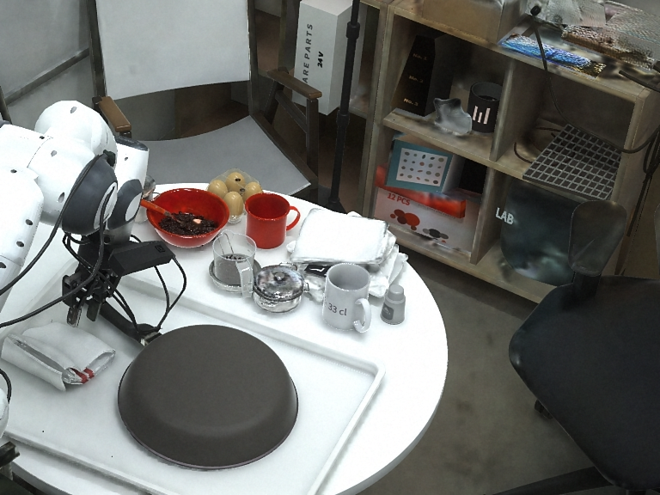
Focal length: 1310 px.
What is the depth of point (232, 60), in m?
3.551
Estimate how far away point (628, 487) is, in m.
2.563
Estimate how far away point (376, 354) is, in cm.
240.6
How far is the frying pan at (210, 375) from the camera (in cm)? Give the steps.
True span ~ 30.5 cm
Edge pixels: (121, 378), (297, 415)
Span in pixels = sqrt((297 - 121)**2 + (415 - 378)**2) = 180 px
Distance from the camera = focal length * true span / span in pixels = 1310 * 30.5 / 180 = 222.0 cm
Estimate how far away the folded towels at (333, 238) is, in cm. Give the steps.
True span ~ 17.4 cm
Edge pixels: (299, 234), (384, 246)
Span in pixels = sqrt((384 - 299)**2 + (246 - 234)**2) = 86 px
Distance from the camera = focal length * true span / span in pixels = 1310 * 17.4 / 86 = 265.0 cm
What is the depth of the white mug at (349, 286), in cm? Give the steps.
True span ~ 12.4 cm
Edge pixels: (345, 329), (352, 263)
Span in pixels = sqrt((352 - 345)**2 + (329 - 263)**2) = 66 px
Distance from the camera = focal length * true span / span in pixels = 1310 * 12.4 / 66 = 246.1 cm
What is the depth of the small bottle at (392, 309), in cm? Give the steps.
True span ~ 7.9 cm
Edge pixels: (391, 324), (394, 284)
Span in pixels = sqrt((394 - 391)**2 + (324 - 284)**2) = 40 px
Distance from the camera = focal length * true span / span in pixels = 1310 * 7.9 / 40 = 258.7 cm
